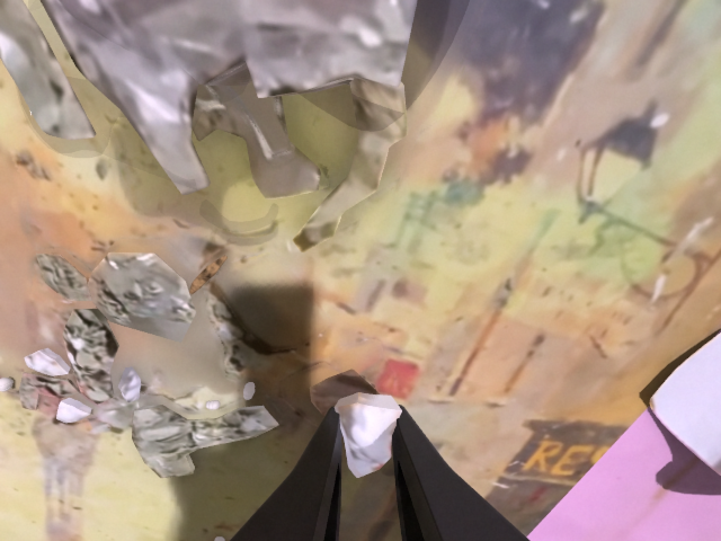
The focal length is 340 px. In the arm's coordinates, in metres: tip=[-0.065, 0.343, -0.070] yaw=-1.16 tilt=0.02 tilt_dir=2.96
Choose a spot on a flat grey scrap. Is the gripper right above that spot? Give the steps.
Flat grey scrap: pixel (134, 290)
Where the gripper would land: (364, 362)
Gap right in the picture ~ -0.078 m
Gap up in the picture ~ 0.034 m
Picture right, in the arm's axes = (cos(yaw), sin(yaw)) = (cos(-1.16), sin(-1.16)) = (0.399, -0.917)
Picture up, in the arm's axes = (-sin(yaw), cos(yaw)) = (0.917, 0.399)
Move = gap right * picture right + gap up * picture up = -0.078 * (0.399, -0.917) + 0.034 * (0.917, 0.399) = (0.000, 0.085) m
New position = tip + move = (-0.065, 0.343) + (0.000, 0.085) = (-0.065, 0.428) m
Distance to move = sqrt(0.000**2 + 0.085**2) = 0.085 m
Lined up (within 0.02 m)? 0.085 >= 0.02, so no
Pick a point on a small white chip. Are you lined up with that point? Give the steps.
Small white chip: pixel (76, 408)
Where the gripper would land: (364, 362)
Gap right in the picture ~ -0.114 m
Gap up in the picture ~ -0.017 m
Picture right, in the arm's axes = (cos(yaw), sin(yaw)) = (cos(-1.16), sin(-1.16)) = (0.399, -0.917)
Picture up, in the arm's axes = (-sin(yaw), cos(yaw)) = (0.917, 0.399)
Move = gap right * picture right + gap up * picture up = -0.114 * (0.399, -0.917) + (-0.017) * (0.917, 0.399) = (-0.061, 0.098) m
New position = tip + move = (-0.065, 0.343) + (-0.061, 0.098) = (-0.126, 0.441) m
Distance to move = sqrt((-0.061)**2 + 0.098**2) = 0.115 m
Lined up (within 0.02 m)? 0.115 >= 0.02, so no
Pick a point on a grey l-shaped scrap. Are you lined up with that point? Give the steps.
Grey l-shaped scrap: pixel (160, 445)
Where the gripper would land: (364, 362)
Gap right in the picture ~ -0.086 m
Gap up in the picture ~ -0.037 m
Picture right, in the arm's axes = (cos(yaw), sin(yaw)) = (cos(-1.16), sin(-1.16)) = (0.399, -0.917)
Picture up, in the arm's axes = (-sin(yaw), cos(yaw)) = (0.917, 0.399)
Move = gap right * picture right + gap up * picture up = -0.086 * (0.399, -0.917) + (-0.037) * (0.917, 0.399) = (-0.068, 0.064) m
New position = tip + move = (-0.065, 0.343) + (-0.068, 0.064) = (-0.133, 0.407) m
Distance to move = sqrt((-0.068)**2 + 0.064**2) = 0.093 m
Lined up (within 0.02 m)? 0.093 >= 0.02, so no
